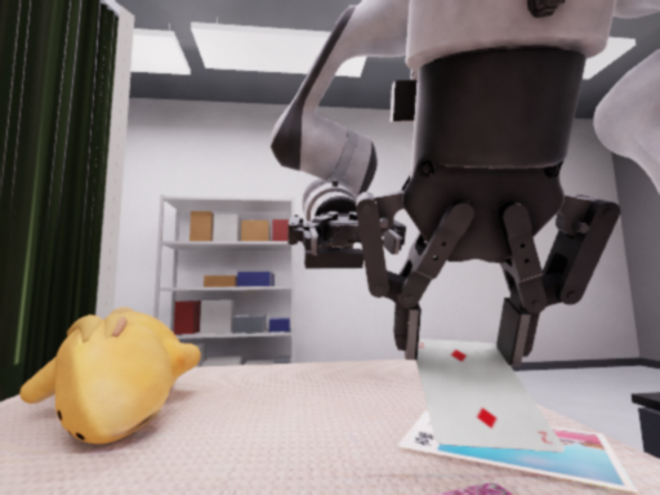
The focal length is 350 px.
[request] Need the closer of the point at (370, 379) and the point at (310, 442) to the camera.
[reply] the point at (310, 442)
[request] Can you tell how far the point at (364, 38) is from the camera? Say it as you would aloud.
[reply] five hundred millimetres
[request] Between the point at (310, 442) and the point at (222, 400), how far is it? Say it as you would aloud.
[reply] one hundred sixty-four millimetres
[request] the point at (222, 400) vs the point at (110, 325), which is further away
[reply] the point at (222, 400)
